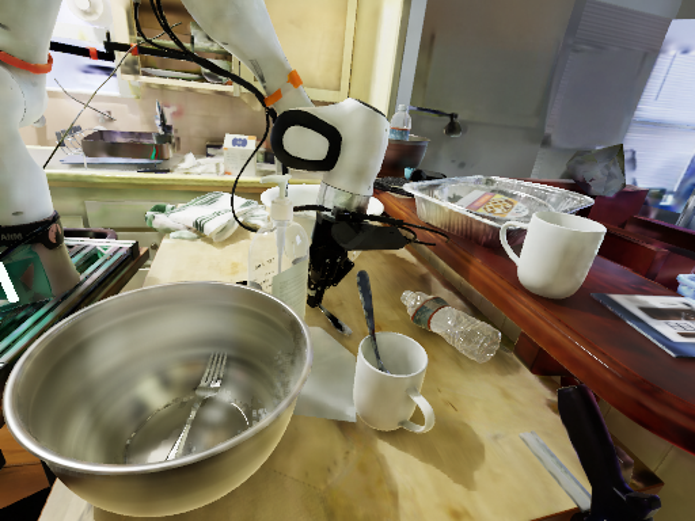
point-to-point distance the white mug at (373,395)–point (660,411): 10.6 in
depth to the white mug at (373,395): 16.3 in
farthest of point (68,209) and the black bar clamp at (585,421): point (68,209)
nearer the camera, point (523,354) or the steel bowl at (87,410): the steel bowl at (87,410)
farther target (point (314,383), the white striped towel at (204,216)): the white striped towel at (204,216)
